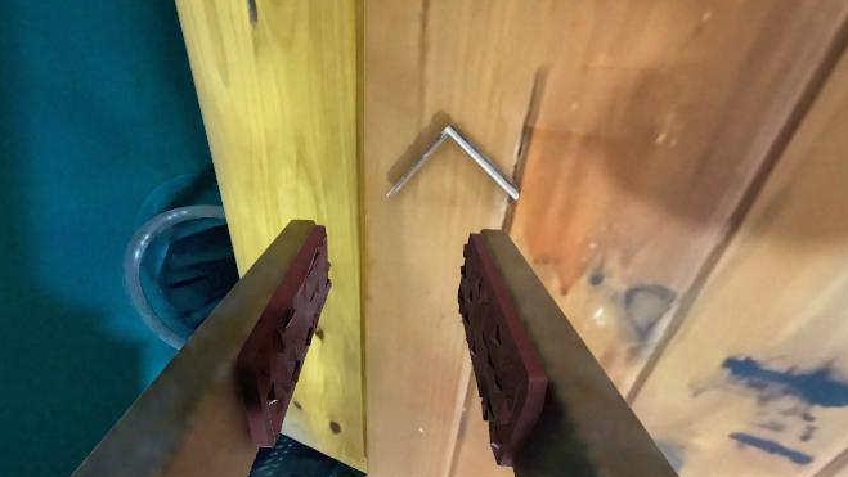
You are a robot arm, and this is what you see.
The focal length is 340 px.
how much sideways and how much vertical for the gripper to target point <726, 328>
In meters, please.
Right: 0.208 m, then down: 0.102 m.
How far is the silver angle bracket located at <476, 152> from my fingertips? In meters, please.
0.173 m.
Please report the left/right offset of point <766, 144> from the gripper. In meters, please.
Right: 0.182 m.
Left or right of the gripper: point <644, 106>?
Right.
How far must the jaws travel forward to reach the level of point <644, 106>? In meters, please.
0.147 m.
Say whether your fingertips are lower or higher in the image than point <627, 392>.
Higher.
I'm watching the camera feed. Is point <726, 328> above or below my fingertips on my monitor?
Below.
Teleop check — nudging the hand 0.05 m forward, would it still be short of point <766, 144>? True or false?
True.
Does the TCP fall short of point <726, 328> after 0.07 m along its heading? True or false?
True.
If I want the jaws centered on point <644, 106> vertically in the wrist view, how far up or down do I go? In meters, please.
Up: 0.021 m.
